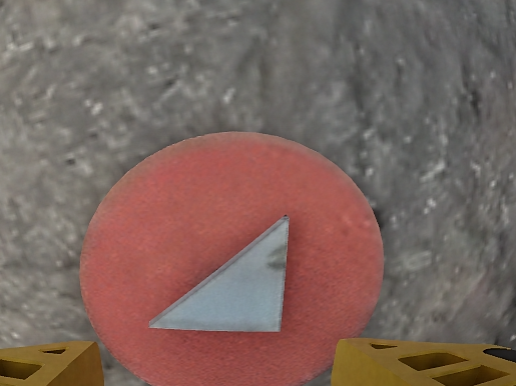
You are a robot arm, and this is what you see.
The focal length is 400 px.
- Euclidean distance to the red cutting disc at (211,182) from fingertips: 0.041 meters
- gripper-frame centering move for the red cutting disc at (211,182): Left by 0.002 meters, up by 0.037 meters
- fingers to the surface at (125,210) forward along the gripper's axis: 0.017 meters
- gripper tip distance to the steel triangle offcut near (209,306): 0.015 meters
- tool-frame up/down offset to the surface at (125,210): Up by 0.031 meters
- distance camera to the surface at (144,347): 0.102 meters
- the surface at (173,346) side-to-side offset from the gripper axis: Left by 0.012 meters
